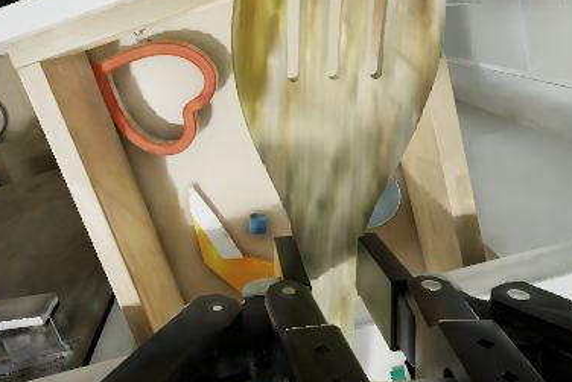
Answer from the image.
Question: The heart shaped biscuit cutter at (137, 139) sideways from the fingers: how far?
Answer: Estimate: 0.114m to the left.

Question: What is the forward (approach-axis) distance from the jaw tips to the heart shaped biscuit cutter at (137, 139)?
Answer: Around 0.245m forward.

